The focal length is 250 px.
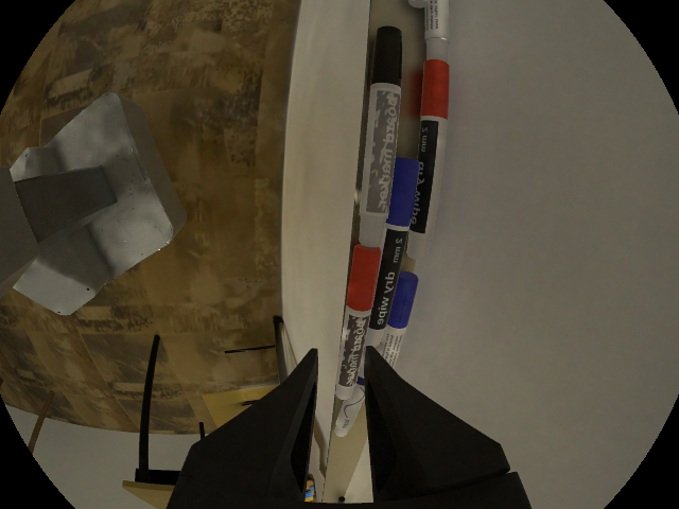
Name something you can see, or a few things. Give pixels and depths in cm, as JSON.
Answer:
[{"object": "black-capped marker", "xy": [384, 133], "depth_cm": 12.5}, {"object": "red cylinder", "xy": [360, 270], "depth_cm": 15.3}, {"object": "red-capped marker", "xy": [359, 331], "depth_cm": 16.7}]

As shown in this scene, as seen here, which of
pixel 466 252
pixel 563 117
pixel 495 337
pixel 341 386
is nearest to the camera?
pixel 563 117

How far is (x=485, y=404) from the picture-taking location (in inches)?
4.75

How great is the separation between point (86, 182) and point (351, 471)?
0.83 m

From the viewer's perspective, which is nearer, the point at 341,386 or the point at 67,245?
the point at 341,386

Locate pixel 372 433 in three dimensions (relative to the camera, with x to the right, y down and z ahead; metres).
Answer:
(0.013, 0.068, 0.079)

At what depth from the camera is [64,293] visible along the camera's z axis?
38.3 centimetres

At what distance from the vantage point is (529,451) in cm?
8.2

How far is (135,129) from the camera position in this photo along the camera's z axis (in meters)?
0.48

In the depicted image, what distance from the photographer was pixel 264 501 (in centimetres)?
2.8

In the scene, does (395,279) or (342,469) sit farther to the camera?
(342,469)

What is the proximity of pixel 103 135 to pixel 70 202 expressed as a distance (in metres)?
0.26

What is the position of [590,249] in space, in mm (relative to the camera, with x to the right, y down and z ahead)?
(105, -2, 69)

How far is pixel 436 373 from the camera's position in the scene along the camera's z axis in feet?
0.55

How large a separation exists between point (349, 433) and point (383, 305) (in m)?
0.21

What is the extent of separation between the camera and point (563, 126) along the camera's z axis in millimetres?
71

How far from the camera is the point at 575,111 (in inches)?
2.49
